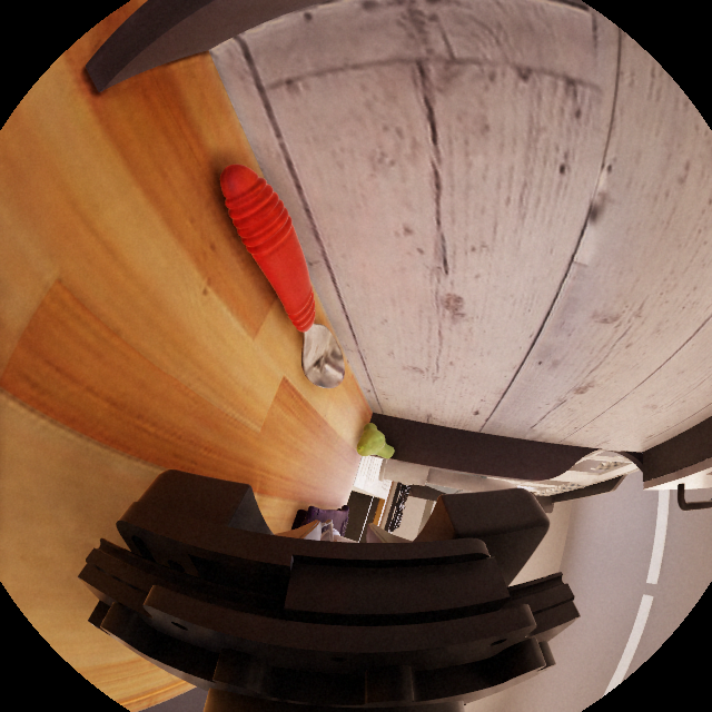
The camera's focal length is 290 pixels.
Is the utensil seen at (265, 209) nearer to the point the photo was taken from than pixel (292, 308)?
Yes.
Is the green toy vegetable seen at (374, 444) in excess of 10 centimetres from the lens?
Yes.
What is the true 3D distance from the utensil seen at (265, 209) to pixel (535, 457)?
Around 31.6 centimetres.
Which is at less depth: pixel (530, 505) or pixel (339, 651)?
Pixel (339, 651).
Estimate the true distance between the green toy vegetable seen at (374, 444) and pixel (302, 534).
Around 17.5 centimetres.
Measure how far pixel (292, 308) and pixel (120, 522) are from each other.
Around 10.1 centimetres.
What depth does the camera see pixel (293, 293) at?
Around 11.2 centimetres.
